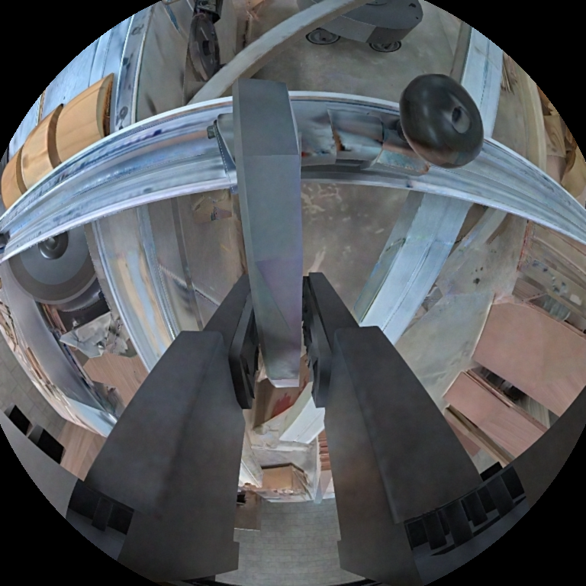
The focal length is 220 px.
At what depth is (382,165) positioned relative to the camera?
119mm

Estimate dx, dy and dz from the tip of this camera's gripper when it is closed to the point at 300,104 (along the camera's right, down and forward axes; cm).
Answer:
(0.7, -10.5, 1.8)

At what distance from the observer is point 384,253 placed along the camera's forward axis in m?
0.277

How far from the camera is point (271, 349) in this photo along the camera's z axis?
4.6 centimetres

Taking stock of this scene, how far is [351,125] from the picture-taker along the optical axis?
95mm

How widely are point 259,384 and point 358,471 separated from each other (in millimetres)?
1334

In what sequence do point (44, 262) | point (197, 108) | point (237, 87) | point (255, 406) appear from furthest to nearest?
point (255, 406)
point (44, 262)
point (197, 108)
point (237, 87)

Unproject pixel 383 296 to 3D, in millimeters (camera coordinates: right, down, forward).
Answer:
(118, 4, 273)

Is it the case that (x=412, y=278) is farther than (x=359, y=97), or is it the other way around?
(x=412, y=278)

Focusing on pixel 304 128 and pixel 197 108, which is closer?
pixel 304 128

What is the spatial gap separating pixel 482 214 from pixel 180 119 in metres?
0.950

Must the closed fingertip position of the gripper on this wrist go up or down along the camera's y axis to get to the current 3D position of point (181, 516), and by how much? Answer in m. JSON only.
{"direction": "down", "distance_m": 0.018}

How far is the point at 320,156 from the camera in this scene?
4.36 inches

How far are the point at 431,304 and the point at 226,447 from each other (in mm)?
830

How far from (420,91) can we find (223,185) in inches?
5.31

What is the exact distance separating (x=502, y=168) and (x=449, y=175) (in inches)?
3.87

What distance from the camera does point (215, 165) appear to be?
0.139 metres

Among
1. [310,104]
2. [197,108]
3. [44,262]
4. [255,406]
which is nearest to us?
[310,104]

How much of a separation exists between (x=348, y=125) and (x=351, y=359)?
4.90 inches

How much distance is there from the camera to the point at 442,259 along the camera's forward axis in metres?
0.251

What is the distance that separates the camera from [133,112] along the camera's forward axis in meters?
0.151

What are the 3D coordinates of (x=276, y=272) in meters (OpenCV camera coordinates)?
(-0.002, -0.003, 0.033)

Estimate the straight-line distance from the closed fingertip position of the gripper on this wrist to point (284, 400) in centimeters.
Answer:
105.0

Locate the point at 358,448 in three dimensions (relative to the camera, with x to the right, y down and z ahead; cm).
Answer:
(0.7, 1.6, 1.9)

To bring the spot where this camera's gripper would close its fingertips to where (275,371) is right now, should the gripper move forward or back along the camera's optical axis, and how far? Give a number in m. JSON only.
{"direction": "back", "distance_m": 0.018}

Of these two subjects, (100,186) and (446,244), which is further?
(446,244)

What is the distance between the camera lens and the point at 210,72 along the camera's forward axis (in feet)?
1.226
